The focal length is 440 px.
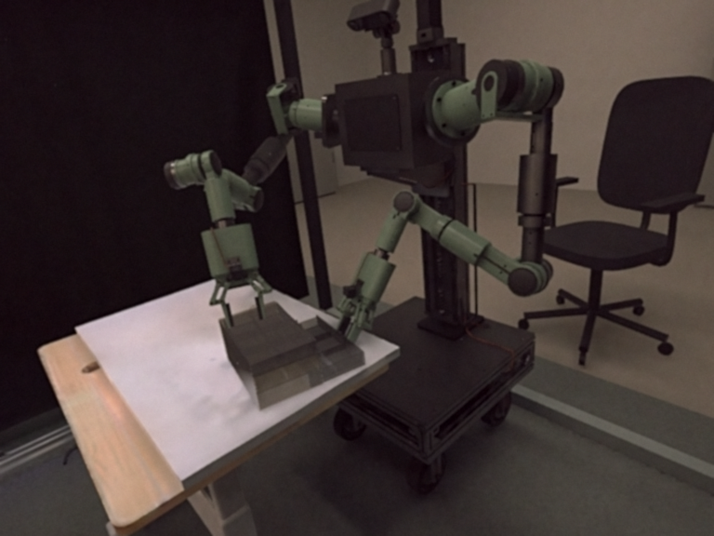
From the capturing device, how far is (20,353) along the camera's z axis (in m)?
1.733

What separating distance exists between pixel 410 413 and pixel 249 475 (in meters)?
0.698

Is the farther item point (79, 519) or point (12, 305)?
point (12, 305)

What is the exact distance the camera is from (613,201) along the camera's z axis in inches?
82.85

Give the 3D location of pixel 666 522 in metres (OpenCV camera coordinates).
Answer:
(0.846, 0.696, 1.211)

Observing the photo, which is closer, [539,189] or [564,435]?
[539,189]

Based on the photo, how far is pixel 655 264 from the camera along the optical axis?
177.3cm

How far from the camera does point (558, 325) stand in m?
2.239

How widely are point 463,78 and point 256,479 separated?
1386 mm

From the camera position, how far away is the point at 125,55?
178.4cm

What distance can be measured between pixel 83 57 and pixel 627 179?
7.689ft

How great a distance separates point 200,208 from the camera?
6.968ft

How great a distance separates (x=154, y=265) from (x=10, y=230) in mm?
544

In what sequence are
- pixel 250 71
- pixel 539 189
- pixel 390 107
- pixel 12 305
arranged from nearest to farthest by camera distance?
pixel 539 189 → pixel 390 107 → pixel 12 305 → pixel 250 71

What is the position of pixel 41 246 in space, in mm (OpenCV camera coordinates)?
(-1220, -84, 1711)

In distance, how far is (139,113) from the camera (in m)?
1.856

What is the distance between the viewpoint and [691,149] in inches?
69.76
